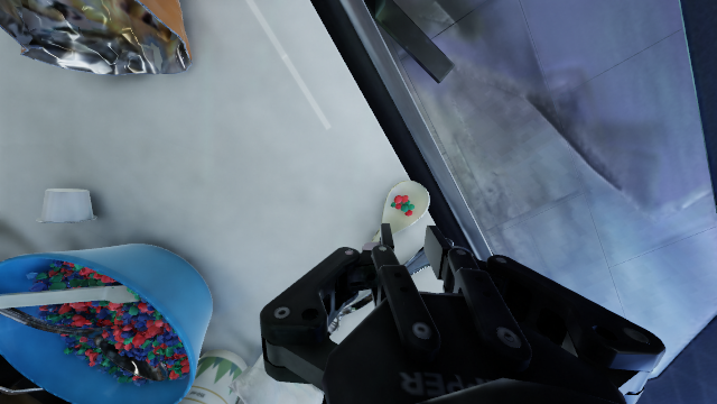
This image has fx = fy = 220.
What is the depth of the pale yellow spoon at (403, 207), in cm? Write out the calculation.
True span ≈ 3.6 cm
Endpoints: (388, 192), (417, 221)
Span in the image = √((417 − 388)² + (221 − 192)²) = 41 px
Depth = focal length × true span / span in the image = 220 × 3.6 / 41 = 19.3 cm
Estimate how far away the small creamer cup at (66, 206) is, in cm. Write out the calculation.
True span ≈ 3.0 cm
Endpoints: (66, 188), (66, 223)
Span in the image = 223 − 188 = 35 px
Depth = focal length × true span / span in the image = 220 × 3.0 / 35 = 18.9 cm
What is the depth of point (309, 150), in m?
0.190
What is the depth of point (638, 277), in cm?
115.8
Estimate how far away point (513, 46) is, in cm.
87.6
